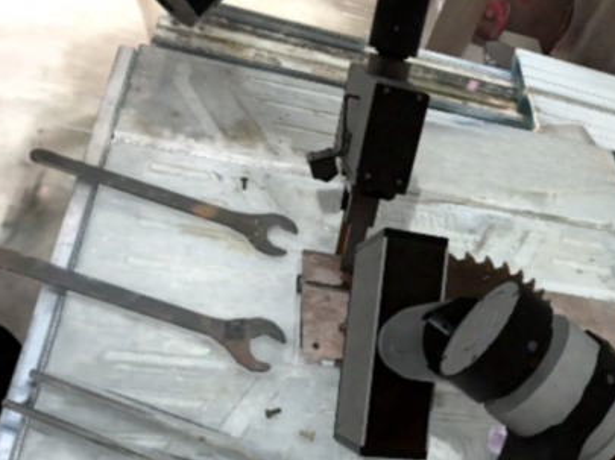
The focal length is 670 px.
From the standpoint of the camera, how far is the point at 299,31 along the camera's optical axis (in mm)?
985

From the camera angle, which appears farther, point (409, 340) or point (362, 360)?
point (362, 360)

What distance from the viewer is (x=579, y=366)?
0.260m

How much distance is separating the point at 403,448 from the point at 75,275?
0.331 metres

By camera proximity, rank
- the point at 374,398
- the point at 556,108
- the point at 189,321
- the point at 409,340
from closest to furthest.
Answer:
1. the point at 409,340
2. the point at 374,398
3. the point at 189,321
4. the point at 556,108

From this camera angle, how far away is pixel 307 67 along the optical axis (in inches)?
36.73

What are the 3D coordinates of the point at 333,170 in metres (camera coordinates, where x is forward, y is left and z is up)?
(0.606, -0.025, 0.051)

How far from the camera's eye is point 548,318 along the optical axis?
266mm

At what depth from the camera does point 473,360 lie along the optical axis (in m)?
0.263

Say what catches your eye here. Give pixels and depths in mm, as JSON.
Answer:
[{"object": "open end wrench", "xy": [132, 185], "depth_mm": 676}]

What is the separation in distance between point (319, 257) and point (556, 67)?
598 mm

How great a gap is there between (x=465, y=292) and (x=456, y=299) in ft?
1.038

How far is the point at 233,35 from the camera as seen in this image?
95.3cm

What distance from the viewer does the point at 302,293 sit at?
617mm

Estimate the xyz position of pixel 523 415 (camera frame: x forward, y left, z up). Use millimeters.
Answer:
(265, -90, -77)

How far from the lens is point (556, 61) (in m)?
1.039

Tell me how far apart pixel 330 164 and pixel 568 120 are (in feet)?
1.613

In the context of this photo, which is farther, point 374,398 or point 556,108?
point 556,108
